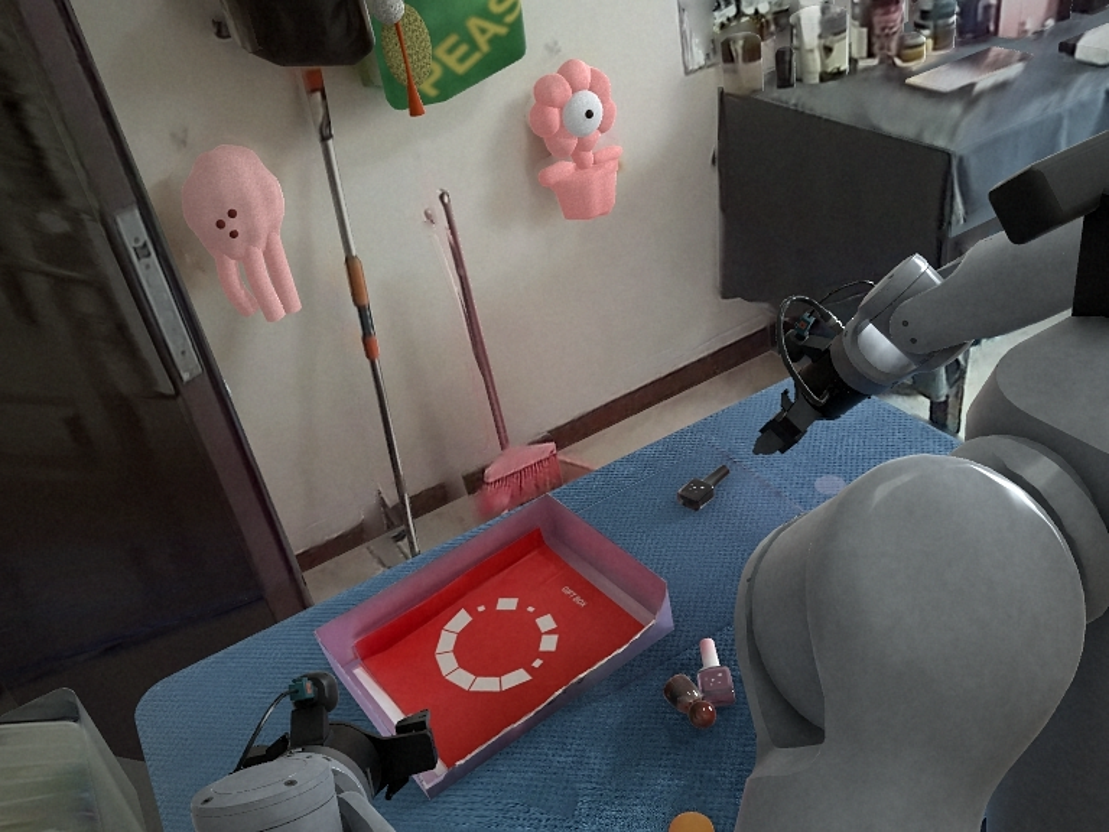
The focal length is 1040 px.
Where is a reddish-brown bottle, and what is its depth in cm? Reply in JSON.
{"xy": [686, 695], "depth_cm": 102.9}
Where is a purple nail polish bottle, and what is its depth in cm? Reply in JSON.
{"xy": [712, 683], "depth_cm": 104.6}
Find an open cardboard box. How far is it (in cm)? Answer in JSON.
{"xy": [640, 594], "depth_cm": 117.0}
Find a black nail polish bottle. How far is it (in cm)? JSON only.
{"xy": [693, 496], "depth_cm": 129.3}
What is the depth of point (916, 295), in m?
0.977
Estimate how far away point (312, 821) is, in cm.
55.6
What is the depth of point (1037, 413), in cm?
46.7
